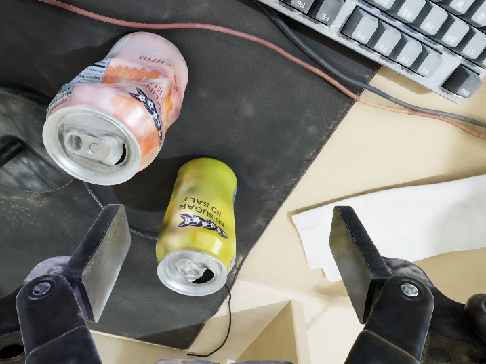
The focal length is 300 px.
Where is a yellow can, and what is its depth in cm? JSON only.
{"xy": [196, 241], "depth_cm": 22.4}
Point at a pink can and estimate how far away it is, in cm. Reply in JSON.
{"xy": [109, 110], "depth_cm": 15.7}
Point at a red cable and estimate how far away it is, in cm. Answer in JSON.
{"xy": [341, 87], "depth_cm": 25.7}
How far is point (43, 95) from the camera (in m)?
0.28
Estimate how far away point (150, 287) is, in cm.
41.9
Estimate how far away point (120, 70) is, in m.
0.20
